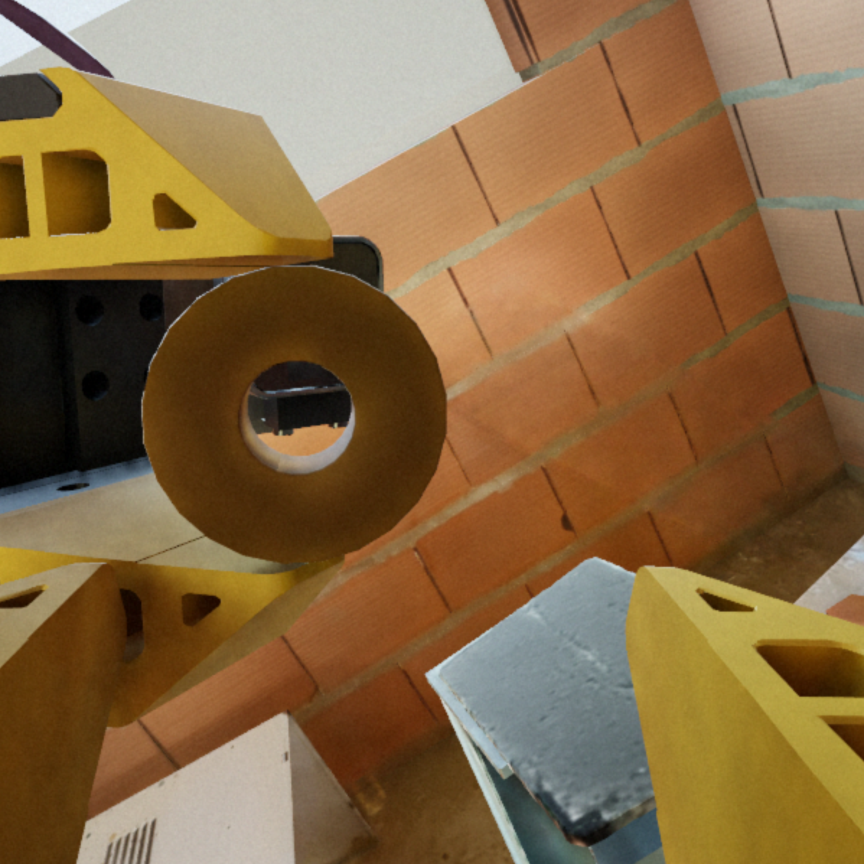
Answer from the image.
Operator: From the wrist camera view, how far is the spot at pixel x=12, y=417 from the fingertips?
(A) 15.8 cm (B) 2.8 cm (C) 8.9 cm (D) 5.0 cm
Robot: (C)
